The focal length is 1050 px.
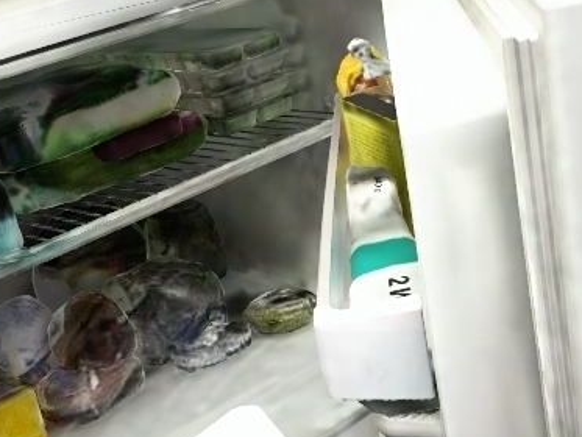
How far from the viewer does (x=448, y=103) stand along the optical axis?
495mm

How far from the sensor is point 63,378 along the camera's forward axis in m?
1.25

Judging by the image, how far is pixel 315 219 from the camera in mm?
1431

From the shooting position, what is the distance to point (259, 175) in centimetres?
148.8

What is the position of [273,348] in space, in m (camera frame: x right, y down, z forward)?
(-0.022, 0.166, 1.343)

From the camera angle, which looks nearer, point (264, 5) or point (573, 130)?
point (573, 130)

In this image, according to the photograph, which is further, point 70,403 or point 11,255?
point 70,403

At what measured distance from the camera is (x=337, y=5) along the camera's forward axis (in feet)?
4.14

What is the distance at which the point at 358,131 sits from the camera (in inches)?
34.70

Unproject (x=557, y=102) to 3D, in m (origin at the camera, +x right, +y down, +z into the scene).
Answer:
(0.108, -0.047, 0.429)

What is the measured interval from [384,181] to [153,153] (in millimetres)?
471

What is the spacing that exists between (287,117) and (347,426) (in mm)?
443

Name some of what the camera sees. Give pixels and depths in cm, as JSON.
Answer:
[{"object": "food bags", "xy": [60, 408], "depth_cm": 123.0}, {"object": "stacked plastic containers", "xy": [220, 102], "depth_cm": 127.2}]

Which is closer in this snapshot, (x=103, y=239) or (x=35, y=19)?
(x=35, y=19)

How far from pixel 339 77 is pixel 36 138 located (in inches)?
12.74

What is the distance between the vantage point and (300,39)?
1.33 meters

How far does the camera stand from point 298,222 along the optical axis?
1.46m

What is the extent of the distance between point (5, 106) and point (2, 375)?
0.32 meters
